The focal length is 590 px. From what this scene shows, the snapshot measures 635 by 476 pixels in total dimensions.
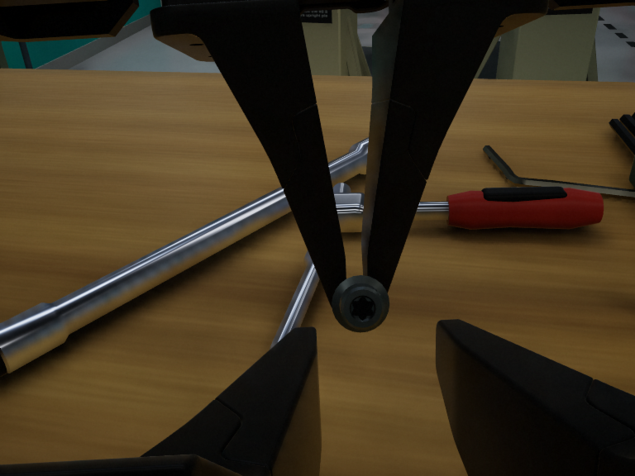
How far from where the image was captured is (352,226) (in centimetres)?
31.0

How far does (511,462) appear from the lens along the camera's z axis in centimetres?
7.6

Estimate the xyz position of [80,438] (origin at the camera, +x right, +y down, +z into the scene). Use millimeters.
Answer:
(-82, 69, 204)

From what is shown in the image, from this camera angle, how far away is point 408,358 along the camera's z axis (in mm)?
233

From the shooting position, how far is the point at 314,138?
12.3 centimetres

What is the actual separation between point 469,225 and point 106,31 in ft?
0.677

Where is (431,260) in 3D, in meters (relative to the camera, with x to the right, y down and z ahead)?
(0.057, 0.011, 0.292)

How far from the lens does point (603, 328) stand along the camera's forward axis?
0.800 ft

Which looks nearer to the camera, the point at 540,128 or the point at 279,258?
the point at 279,258

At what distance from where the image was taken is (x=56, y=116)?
507 mm

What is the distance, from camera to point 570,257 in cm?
29.1

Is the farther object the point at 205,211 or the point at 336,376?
the point at 205,211

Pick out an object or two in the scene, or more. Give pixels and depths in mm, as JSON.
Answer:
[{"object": "bolt", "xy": [370, 302], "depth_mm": 128}, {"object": "red-handled ratchet", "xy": [484, 202], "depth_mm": 303}]

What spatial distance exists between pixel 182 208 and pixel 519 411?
300 mm

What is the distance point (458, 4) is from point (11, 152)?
0.416m

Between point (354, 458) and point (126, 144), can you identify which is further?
point (126, 144)

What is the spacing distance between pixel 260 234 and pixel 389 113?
0.678 feet

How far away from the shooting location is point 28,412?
21.5cm
